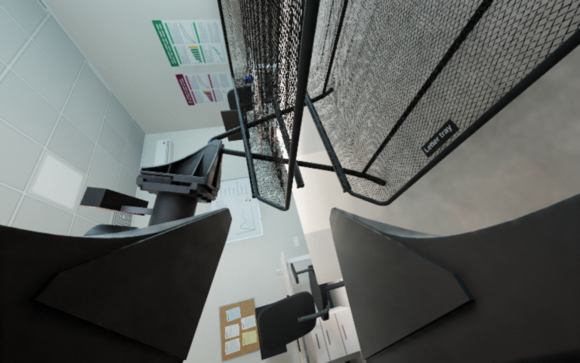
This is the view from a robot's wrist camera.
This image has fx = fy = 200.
Operator: what sideways move puts the gripper in line with the spot at pixel [453, 203]? In centimetres, please. Digits only. Use signs: + is right.
Robot: +19.0
Operator: Teleop check — nudging the hand 42 centimeters forward, would it still be short of the spot at pixel [229, 152]? (yes/no)
Robot: no
Operator: Are the gripper fingertips closer than 20 centimeters to the spot at pixel [303, 55]? (yes/no)
Robot: yes
Operator: How far must the end effector move forward until its tips are level with the spot at pixel [453, 203]? In centimetres, please. Digits only.
Robot: 6.8
